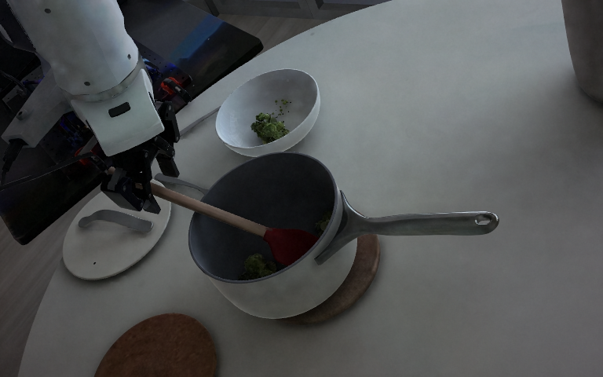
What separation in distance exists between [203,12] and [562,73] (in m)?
0.82

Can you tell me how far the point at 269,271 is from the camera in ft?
2.79

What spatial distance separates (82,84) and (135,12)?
102.1 cm

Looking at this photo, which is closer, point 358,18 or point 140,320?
point 140,320

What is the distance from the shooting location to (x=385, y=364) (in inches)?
29.41

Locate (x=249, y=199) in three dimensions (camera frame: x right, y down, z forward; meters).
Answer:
(-0.073, 0.015, 0.910)

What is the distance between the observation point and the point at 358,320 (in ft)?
2.61

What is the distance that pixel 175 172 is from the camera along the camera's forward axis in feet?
2.76

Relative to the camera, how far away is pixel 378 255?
83.4cm

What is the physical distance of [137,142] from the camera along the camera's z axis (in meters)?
0.64

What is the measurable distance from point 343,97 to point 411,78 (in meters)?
0.12

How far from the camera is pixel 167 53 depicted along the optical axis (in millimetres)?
1396

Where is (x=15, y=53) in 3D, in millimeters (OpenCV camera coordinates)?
(-668, -316, 1523)

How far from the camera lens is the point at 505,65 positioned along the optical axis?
3.223 feet

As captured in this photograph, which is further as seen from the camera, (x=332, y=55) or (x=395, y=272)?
(x=332, y=55)

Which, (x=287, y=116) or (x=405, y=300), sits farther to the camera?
(x=287, y=116)

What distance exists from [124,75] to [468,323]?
0.46 m
